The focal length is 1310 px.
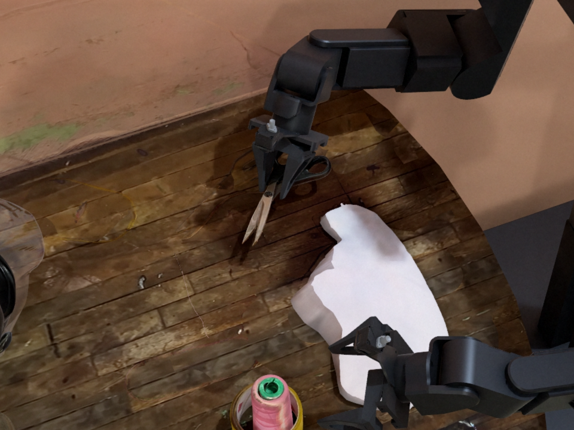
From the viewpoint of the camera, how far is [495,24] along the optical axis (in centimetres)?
183.1

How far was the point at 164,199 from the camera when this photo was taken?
1.926 metres

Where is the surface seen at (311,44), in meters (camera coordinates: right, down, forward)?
(0.034, -0.240, 1.832)

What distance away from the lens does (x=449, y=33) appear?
191.6 centimetres

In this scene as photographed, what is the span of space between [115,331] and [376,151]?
0.481 m

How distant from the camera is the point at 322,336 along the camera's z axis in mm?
1787

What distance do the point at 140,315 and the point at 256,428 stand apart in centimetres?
25.3

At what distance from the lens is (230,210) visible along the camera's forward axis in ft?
6.273

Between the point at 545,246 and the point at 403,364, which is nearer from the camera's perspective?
the point at 403,364

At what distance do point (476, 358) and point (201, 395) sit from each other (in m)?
0.419

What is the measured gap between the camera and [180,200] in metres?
1.924

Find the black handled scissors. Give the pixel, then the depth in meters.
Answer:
(267, 196), 1.860 meters

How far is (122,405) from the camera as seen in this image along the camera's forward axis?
1.735 metres

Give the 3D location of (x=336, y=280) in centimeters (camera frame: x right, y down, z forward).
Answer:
(6.8, 9.0, 178.7)

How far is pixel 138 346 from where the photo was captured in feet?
5.858

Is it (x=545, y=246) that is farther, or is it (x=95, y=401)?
(x=545, y=246)

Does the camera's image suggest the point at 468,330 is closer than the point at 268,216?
Yes

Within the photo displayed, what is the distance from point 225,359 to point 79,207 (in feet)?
1.109
